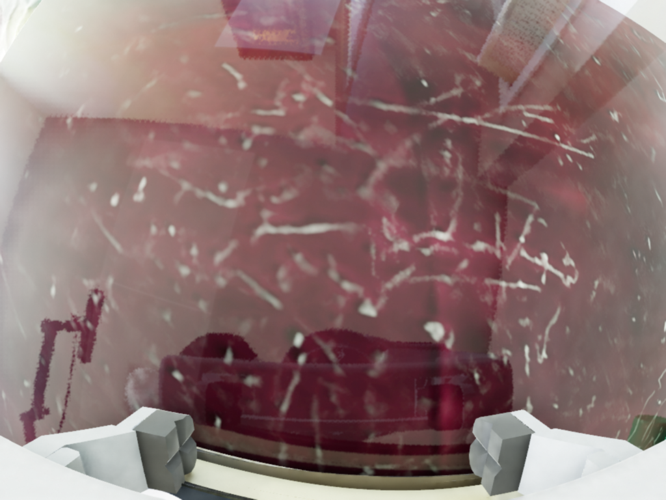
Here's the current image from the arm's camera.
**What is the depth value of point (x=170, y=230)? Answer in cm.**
11.0 cm

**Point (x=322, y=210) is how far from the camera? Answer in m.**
0.111 m

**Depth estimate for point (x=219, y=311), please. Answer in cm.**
10.5 cm

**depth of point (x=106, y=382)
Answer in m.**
0.100 m

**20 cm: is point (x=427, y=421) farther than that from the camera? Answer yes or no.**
no

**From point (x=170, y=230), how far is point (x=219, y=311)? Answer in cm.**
3.4 cm

